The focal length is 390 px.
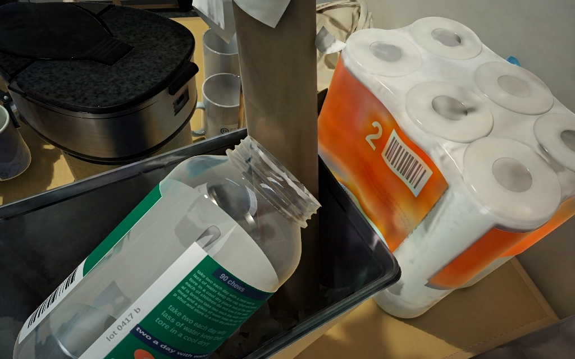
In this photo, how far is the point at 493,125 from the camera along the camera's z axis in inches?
17.12

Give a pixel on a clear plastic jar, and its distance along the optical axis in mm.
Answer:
[170,270], 163 mm

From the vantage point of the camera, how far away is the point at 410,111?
0.43 metres

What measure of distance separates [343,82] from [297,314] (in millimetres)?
285

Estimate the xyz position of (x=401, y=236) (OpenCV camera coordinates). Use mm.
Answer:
(145, 72, 497)

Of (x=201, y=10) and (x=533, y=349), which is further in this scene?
(x=533, y=349)

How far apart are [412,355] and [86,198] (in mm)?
504

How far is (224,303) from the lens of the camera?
17.0cm

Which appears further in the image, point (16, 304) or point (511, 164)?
point (511, 164)

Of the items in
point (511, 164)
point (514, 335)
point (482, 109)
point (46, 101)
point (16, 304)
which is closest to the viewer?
point (16, 304)

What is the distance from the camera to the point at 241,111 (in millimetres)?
499

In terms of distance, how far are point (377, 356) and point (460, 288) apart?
0.19 metres

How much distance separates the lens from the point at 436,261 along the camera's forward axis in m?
0.45

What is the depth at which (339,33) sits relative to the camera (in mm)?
863

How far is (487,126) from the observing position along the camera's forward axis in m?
0.43

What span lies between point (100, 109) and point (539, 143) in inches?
17.42

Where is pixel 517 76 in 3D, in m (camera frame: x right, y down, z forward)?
(0.292, -0.132, 0.497)

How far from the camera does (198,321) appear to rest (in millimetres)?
169
